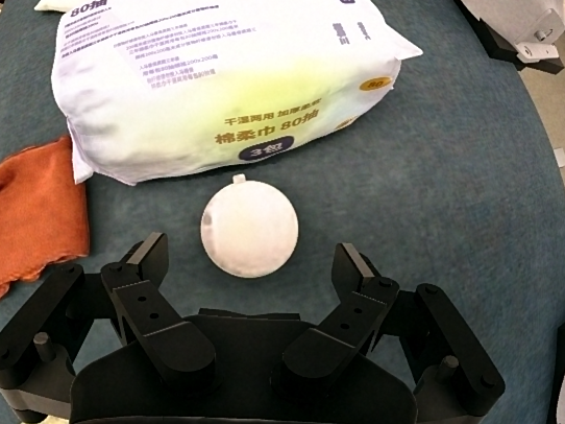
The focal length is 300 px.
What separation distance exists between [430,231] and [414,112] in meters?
0.106

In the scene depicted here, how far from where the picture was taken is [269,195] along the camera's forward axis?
160 mm

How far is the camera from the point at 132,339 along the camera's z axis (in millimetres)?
80

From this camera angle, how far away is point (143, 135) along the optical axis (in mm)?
134

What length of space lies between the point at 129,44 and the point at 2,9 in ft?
1.369

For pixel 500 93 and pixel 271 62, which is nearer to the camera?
pixel 271 62

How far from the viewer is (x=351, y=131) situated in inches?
9.05

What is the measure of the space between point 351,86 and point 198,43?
8.4cm

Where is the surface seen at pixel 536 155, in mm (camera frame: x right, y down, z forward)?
(306, -61, 259)

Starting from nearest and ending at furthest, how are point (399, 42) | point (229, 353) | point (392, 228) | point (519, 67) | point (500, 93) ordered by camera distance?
point (229, 353), point (399, 42), point (392, 228), point (500, 93), point (519, 67)

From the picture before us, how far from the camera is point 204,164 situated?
171 mm

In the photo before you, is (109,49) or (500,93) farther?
(500,93)

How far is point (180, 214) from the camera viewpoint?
20.1 cm

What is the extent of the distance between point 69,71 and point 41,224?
0.111 metres

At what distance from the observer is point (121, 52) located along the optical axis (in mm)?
114

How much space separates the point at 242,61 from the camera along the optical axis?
12.4 centimetres

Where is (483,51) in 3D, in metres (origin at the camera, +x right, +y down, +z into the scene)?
(0.264, -0.194, 0.280)

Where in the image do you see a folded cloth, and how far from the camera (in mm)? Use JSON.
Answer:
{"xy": [24, 234], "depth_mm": 153}

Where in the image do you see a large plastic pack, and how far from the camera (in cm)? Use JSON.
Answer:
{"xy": [258, 99], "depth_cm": 13.2}
